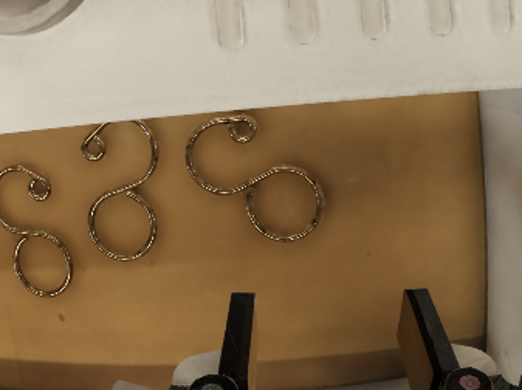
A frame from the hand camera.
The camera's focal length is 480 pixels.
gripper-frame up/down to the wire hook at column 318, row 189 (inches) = up by 0.3
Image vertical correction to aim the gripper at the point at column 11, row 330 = down
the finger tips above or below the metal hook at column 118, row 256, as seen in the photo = below
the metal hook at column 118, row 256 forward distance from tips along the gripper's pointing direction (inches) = 2.6
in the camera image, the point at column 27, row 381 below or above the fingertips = below
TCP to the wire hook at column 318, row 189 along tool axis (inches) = 3.0
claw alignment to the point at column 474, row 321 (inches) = right by 3.2; down by 2.4
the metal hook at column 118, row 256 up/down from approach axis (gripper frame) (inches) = down by 1.0
